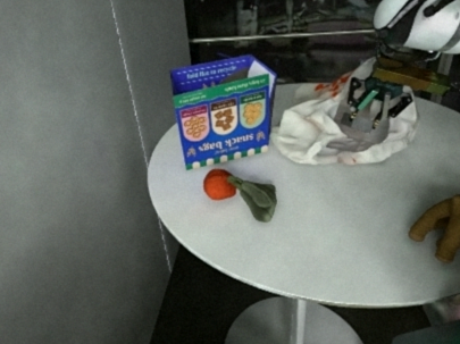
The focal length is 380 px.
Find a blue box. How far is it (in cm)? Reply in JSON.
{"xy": [215, 124], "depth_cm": 94.1}
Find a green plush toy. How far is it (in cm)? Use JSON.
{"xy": [259, 193], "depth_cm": 82.0}
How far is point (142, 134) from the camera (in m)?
1.609
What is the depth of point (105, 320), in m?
1.302
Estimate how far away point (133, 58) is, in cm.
149.5
